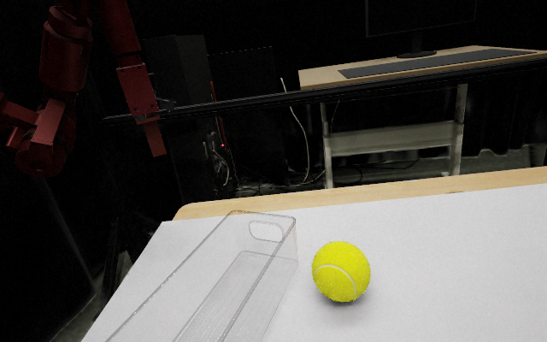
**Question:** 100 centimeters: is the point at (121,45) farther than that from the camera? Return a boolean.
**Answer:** false

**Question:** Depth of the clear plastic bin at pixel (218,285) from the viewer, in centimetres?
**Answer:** roughly 39.8 centimeters

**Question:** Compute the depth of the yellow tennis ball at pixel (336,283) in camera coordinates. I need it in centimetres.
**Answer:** roughly 32.2 centimeters

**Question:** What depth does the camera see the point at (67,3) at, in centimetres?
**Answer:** roughly 45.9 centimeters

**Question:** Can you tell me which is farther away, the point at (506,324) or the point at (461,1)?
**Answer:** the point at (461,1)

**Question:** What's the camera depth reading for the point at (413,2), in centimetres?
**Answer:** roughly 155.0 centimeters

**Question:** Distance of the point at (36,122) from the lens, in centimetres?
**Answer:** roughly 51.7 centimeters

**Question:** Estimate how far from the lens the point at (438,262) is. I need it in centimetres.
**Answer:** roughly 38.7 centimeters

